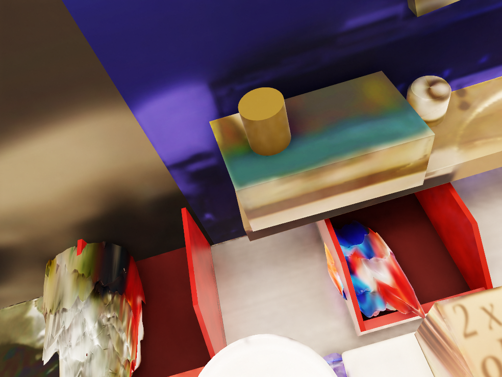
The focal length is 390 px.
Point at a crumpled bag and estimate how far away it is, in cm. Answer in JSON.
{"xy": [107, 330], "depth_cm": 28.3}
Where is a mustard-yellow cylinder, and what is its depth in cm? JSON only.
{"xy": [258, 112], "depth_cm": 21.4}
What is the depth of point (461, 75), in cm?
28.6
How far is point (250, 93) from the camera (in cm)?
22.4
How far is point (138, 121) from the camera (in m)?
0.258
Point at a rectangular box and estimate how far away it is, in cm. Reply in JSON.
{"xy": [329, 152], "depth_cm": 22.6}
